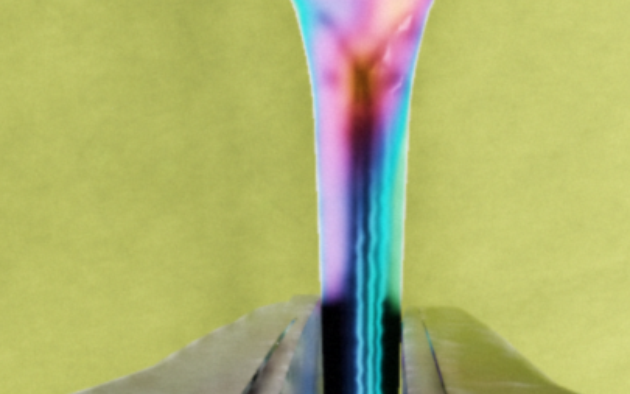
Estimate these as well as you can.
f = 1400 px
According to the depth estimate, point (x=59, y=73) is 16.1cm from the camera.
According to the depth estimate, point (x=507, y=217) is 16.1cm from the camera.
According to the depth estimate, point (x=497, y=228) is 16.1cm from the camera.
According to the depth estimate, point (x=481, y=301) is 16.3cm from the camera.
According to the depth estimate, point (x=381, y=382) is 10.3cm from the camera.
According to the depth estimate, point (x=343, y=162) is 10.1cm from the camera.
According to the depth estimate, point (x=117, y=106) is 16.1cm from the camera.
